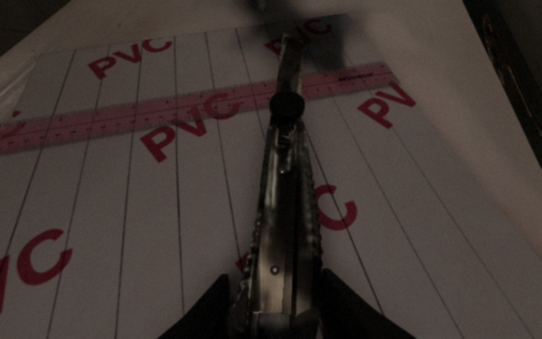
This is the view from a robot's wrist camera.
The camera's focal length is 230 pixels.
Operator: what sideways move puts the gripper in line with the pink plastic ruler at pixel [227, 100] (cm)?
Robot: That's 3.4 cm left.
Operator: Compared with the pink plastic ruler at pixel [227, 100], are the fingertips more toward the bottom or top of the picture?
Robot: The fingertips are nearer the bottom of the picture than the pink plastic ruler at pixel [227, 100].
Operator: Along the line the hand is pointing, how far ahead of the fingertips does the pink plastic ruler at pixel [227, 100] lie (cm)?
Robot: Estimated 10.1 cm.
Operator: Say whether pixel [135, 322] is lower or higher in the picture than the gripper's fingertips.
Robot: Pixel [135, 322] is lower in the picture.
